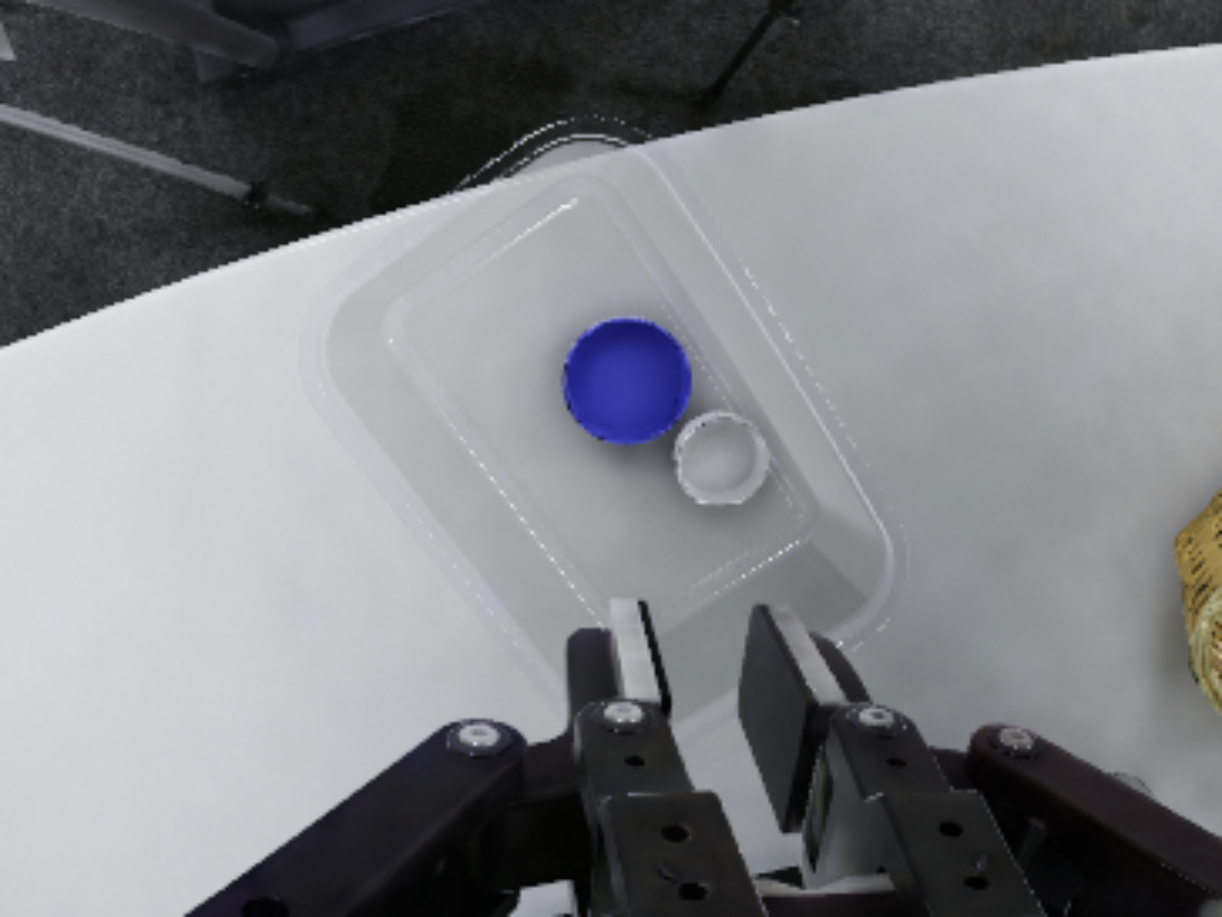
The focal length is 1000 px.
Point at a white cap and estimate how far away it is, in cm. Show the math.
Location: (720, 468)
Edges: (675, 460), (768, 460)
Size in pixels = 768 - 675 = 93 px
Physical size ≈ 3.1 cm
Distance from the camera = focal length * physical size / size in pixels = 1000 * 3.1 / 93 = 33.3 cm
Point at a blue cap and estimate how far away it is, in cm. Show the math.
Location: (602, 377)
Edges: (561, 379), (690, 379)
Size in pixels = 690 - 561 = 129 px
Physical size ≈ 4.1 cm
Distance from the camera = focal length * physical size / size in pixels = 1000 * 4.1 / 129 = 31.8 cm
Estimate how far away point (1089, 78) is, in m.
0.275
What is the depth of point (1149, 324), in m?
0.301
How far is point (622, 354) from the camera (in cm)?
31.1
